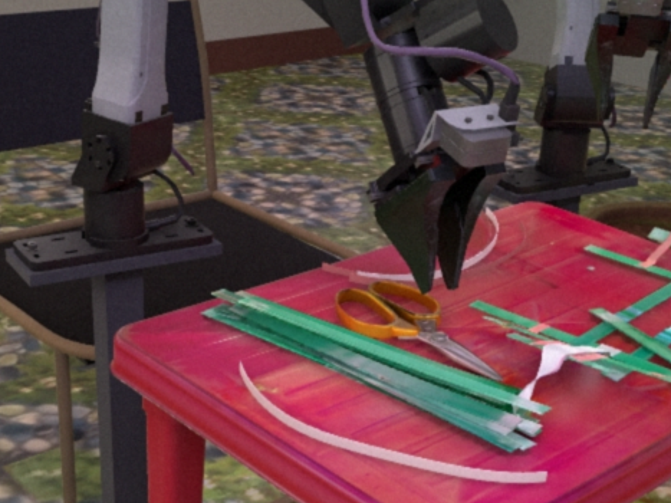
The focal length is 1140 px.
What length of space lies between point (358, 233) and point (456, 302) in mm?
1662

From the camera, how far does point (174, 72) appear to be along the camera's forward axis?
1836mm

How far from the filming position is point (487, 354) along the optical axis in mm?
1044

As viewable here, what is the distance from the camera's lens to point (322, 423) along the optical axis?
90.7 cm

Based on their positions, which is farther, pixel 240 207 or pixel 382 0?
pixel 240 207

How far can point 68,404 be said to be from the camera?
1389 mm

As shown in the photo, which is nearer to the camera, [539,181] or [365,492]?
[365,492]

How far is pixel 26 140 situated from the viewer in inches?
66.30

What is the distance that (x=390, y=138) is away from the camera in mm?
953

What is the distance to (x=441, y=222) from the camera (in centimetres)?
97.6

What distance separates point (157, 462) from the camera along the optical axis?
1.066 meters

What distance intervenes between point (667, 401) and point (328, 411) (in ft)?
0.975

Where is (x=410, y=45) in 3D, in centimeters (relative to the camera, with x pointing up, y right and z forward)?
(17.0, 6.2, 94.9)

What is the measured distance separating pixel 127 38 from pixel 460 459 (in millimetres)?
514

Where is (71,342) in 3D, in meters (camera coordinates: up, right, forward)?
(-0.109, -0.314, 1.354)

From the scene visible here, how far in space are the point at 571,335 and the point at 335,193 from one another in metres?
2.038
